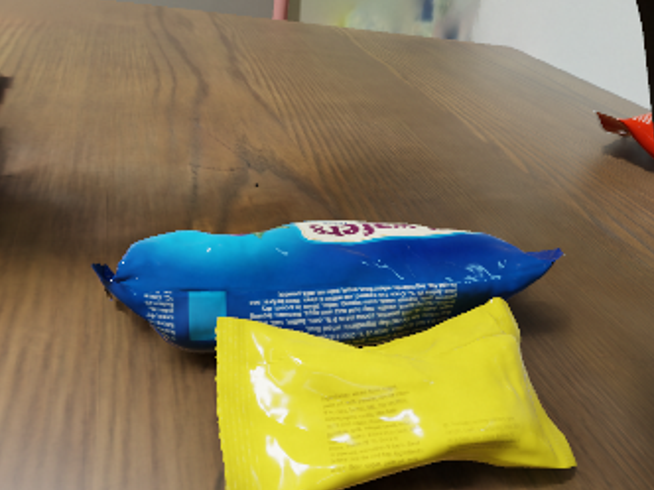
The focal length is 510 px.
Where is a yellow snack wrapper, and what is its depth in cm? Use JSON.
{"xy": [272, 376], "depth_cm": 16.0}
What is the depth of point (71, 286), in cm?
21.3
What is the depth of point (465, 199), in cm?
34.8
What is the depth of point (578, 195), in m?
0.39
